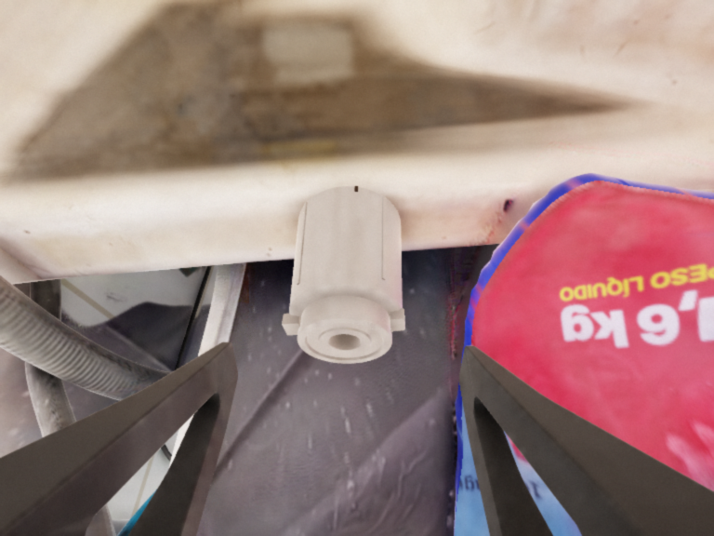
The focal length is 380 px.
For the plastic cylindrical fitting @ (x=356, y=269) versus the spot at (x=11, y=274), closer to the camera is the plastic cylindrical fitting @ (x=356, y=269).
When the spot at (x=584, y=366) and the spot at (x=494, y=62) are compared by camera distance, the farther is the spot at (x=494, y=62).
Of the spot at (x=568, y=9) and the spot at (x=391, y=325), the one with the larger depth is the spot at (x=568, y=9).
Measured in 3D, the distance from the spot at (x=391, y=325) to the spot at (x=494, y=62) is 6.1 in.
